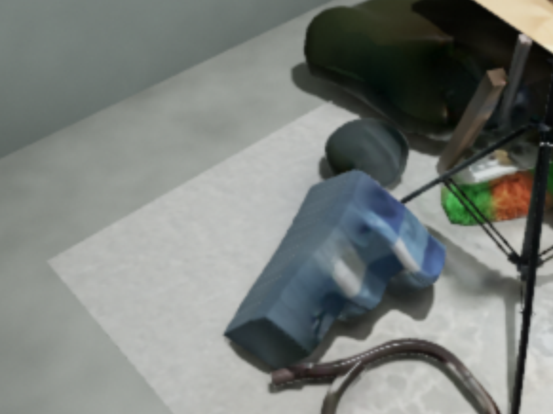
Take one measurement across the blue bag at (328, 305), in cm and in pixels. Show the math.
Actual span ≈ 37.7 cm
Edge pixels: (292, 364), (395, 199)
Span in the image = √((395 − 292)² + (364 − 199)²) = 195 px
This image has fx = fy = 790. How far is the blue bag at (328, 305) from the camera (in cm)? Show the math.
Distance = focal length × actual span / span in the image = 790 × 37.7 / 195 = 152.7 cm
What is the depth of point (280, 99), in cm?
216.4
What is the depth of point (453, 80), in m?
1.830
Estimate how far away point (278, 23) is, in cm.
247.0
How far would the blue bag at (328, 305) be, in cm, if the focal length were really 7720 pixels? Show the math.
Distance = focal length × actual span / span in the image = 7720 × 37.7 / 195 = 1492.5 cm
